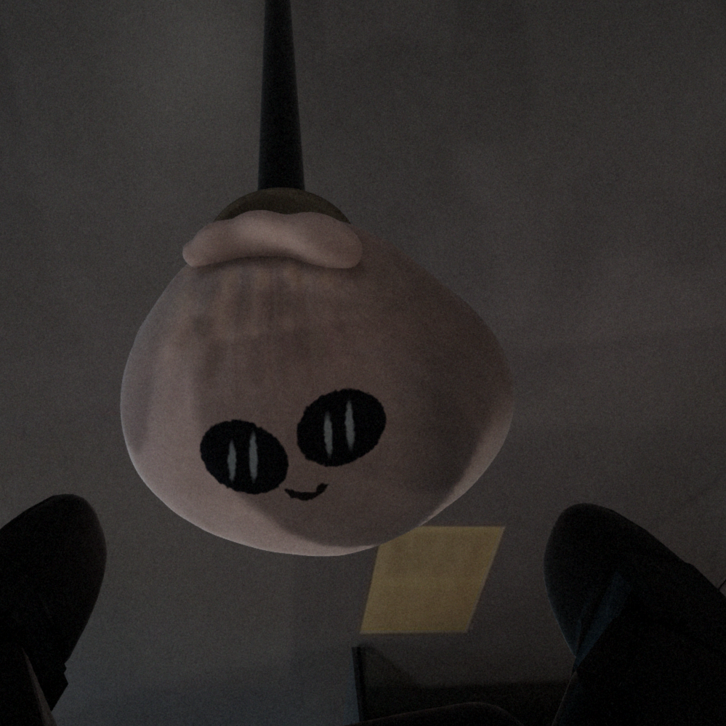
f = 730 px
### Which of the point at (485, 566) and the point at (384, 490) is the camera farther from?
the point at (485, 566)

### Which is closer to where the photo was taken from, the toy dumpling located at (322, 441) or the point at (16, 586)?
the point at (16, 586)

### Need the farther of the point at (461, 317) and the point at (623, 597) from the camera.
the point at (461, 317)

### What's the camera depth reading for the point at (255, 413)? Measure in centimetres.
14.5 cm

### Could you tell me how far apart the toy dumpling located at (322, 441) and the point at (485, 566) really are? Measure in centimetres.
180.5 cm

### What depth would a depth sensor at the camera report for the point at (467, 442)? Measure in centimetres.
15.9 cm

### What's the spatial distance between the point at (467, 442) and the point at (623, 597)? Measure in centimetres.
4.8 cm

